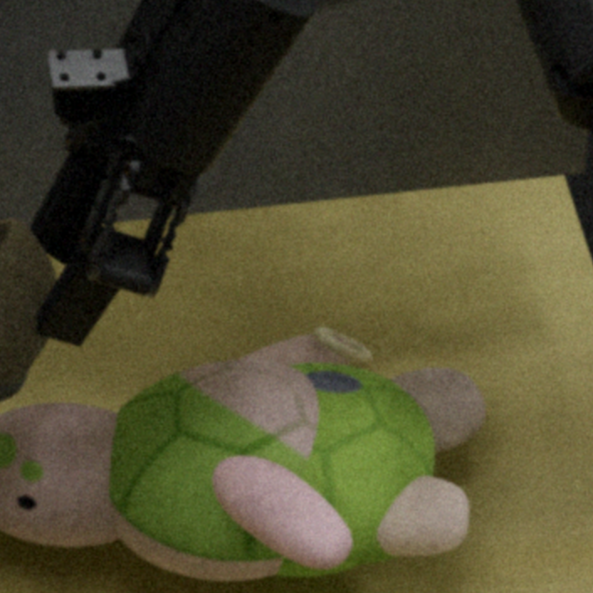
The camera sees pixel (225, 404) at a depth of 115cm.
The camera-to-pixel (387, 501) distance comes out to 113cm.
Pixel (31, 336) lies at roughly 108cm from the camera.
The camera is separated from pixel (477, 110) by 120cm.
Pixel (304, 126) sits 118cm from the camera.
